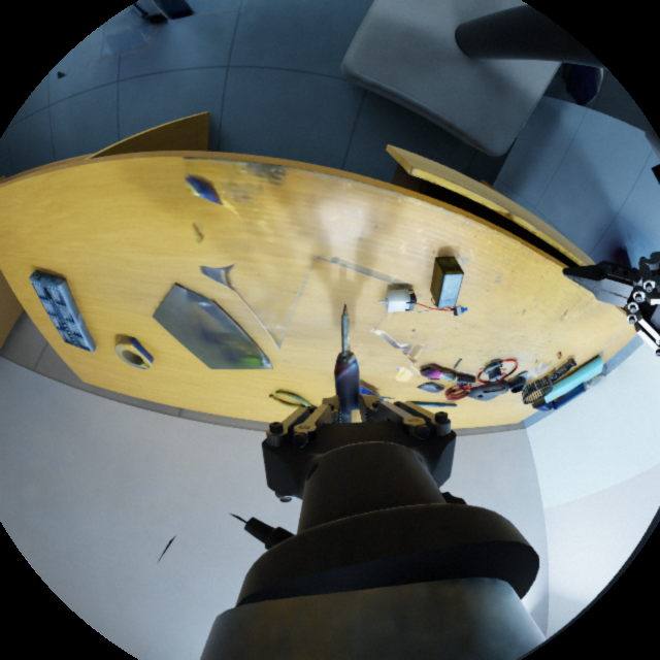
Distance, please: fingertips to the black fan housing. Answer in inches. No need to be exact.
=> From the end effector fingertips to the black fan housing it is 17 in.
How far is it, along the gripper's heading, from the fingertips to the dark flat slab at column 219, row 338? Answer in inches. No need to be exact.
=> To be level with the dark flat slab, the gripper must still advance 2 in.
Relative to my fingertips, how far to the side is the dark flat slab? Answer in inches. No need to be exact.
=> The left/right displacement of the dark flat slab relative to the tool tip is 6 in to the left.
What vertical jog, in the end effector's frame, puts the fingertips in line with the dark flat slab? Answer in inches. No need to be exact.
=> To bring the jaws onto the dark flat slab vertically in the wrist view, the gripper should travel 2 in up.
